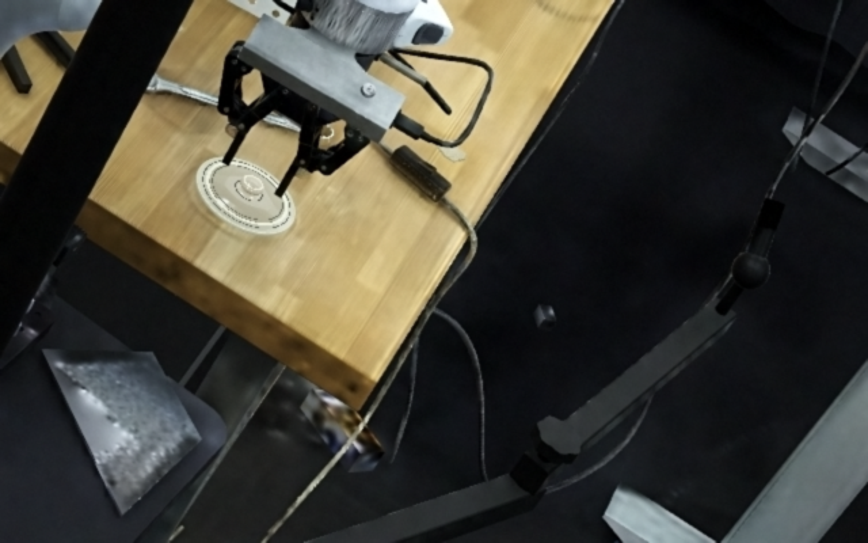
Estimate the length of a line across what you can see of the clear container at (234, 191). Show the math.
True size ≈ 9.3 cm
Endpoints: (196, 172), (294, 220)
Size in pixels = sqrt((294 - 196)^2 + (220 - 172)^2) = 109 px
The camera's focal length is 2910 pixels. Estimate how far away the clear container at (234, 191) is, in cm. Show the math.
Distance from the camera = focal length * true size / size in pixels = 2910 * 9.3 / 109 = 248.3 cm
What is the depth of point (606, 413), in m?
1.82
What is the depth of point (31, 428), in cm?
211.9
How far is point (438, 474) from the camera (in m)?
3.55
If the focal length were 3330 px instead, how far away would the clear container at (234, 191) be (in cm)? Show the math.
Distance from the camera = focal length * true size / size in pixels = 3330 * 9.3 / 109 = 284.1 cm
